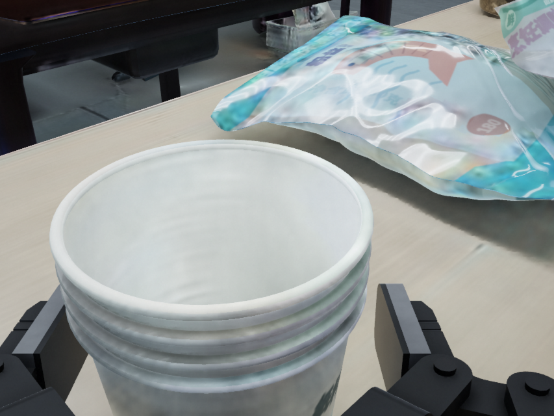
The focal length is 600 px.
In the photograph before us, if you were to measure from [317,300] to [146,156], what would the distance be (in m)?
0.068

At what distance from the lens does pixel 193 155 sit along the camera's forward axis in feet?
0.557

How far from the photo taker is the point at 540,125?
33.6 centimetres

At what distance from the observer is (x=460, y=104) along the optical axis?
0.336m

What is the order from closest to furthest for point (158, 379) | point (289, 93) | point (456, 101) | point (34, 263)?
1. point (158, 379)
2. point (34, 263)
3. point (456, 101)
4. point (289, 93)

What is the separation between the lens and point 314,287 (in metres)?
0.115

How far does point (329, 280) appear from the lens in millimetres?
117

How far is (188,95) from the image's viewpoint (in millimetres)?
473

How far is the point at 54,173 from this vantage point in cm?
36.4

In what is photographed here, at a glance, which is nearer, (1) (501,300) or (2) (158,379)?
(2) (158,379)

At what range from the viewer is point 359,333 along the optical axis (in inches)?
9.74

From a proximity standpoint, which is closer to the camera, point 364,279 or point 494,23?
point 364,279

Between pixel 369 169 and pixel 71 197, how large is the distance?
0.249m

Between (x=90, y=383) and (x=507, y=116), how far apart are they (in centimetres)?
25.0

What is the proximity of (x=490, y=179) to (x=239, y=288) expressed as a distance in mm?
163

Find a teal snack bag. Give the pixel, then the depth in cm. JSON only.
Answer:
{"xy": [430, 124], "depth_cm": 33.3}

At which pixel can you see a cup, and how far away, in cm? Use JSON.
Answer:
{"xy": [143, 357], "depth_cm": 11.7}

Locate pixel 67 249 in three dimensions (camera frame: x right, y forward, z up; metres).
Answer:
(-0.047, 0.136, -0.009)

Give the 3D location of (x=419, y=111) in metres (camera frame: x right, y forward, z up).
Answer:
(0.080, 0.338, 0.054)
